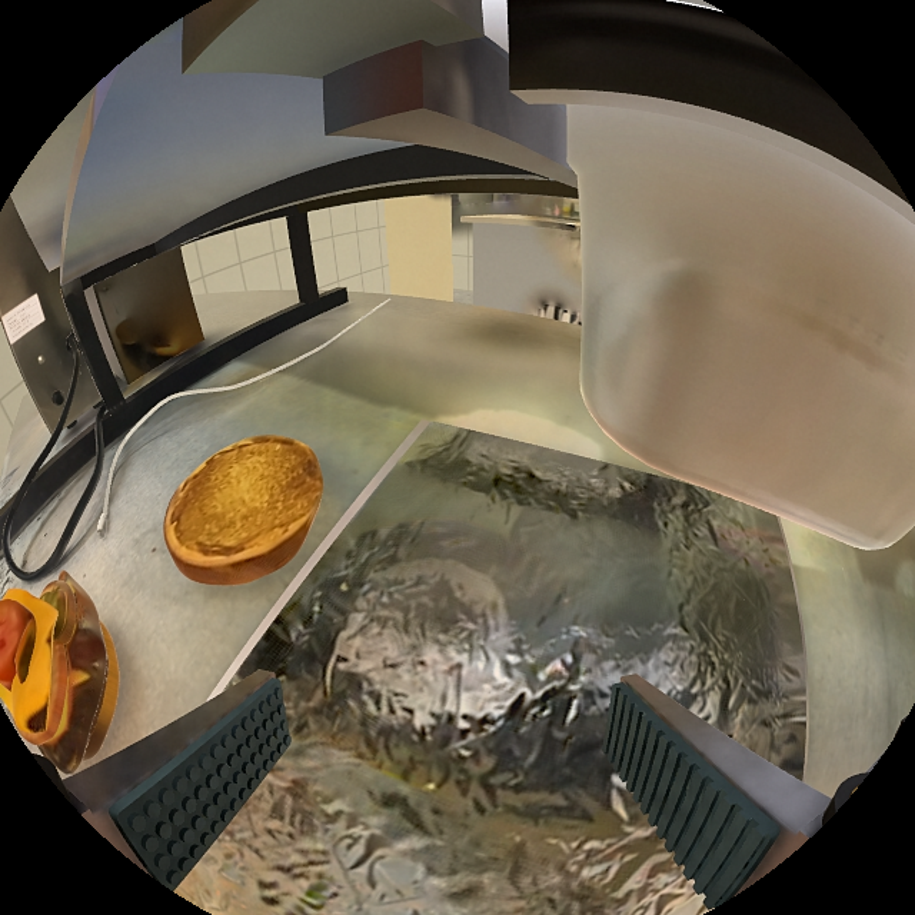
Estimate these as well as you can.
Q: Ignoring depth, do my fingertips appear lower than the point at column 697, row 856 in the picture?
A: no
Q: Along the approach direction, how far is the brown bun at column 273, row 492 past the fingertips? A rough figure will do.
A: 12 centimetres
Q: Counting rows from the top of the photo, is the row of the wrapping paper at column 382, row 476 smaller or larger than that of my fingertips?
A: smaller
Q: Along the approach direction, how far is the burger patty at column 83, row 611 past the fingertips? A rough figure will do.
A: 3 centimetres
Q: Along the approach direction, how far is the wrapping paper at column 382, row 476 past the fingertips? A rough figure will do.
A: 16 centimetres
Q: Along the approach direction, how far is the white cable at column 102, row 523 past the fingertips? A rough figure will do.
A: 11 centimetres
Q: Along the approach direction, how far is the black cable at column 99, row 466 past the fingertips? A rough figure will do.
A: 14 centimetres
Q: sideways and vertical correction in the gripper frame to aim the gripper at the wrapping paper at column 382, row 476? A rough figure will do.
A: left by 5 centimetres; up by 8 centimetres
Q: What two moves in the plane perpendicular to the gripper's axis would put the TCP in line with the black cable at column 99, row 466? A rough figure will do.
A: left by 35 centimetres; up by 8 centimetres
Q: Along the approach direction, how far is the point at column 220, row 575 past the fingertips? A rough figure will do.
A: 8 centimetres
